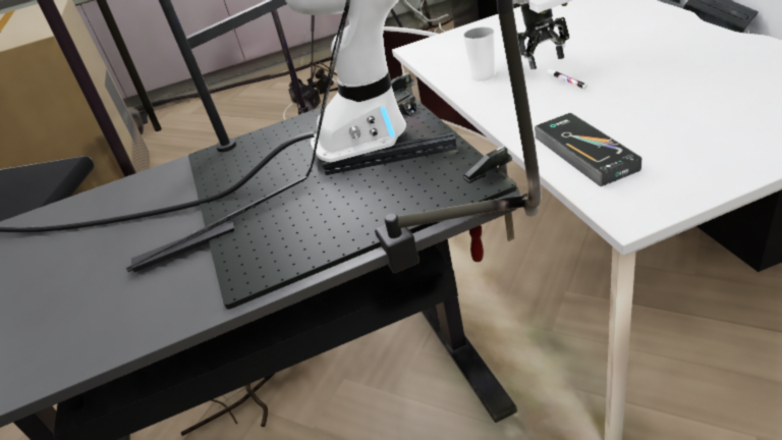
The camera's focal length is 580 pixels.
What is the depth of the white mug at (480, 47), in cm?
157.9
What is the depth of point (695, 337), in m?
1.700
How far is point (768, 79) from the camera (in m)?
1.351
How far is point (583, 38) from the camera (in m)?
1.732
